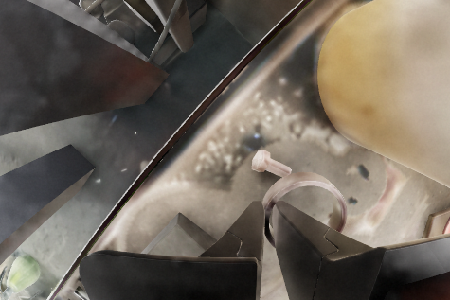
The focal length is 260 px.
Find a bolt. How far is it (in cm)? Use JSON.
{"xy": [282, 169], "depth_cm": 12.3}
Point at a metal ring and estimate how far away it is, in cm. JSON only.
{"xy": [276, 188], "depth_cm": 10.2}
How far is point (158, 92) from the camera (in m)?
0.907
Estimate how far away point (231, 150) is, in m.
0.124
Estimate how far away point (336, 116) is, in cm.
11.4
